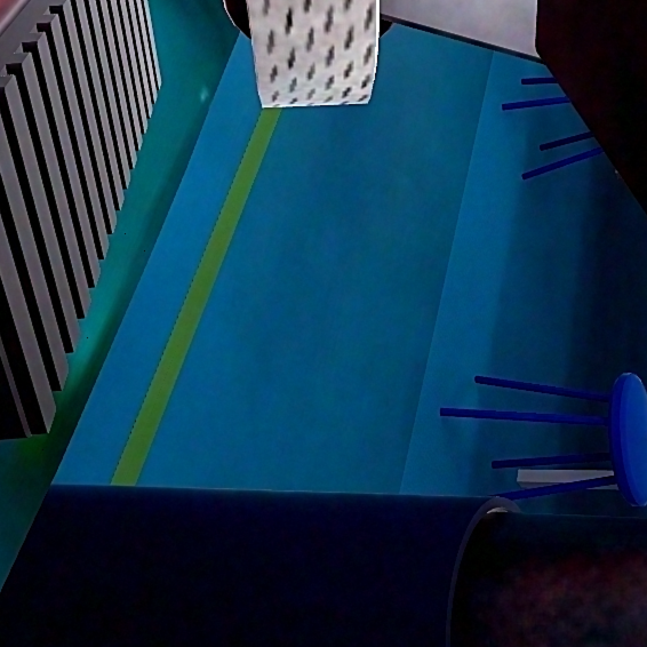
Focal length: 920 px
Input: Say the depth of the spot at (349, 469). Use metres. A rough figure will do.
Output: The depth is 2.01 metres.
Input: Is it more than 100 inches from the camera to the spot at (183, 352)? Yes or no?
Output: No.
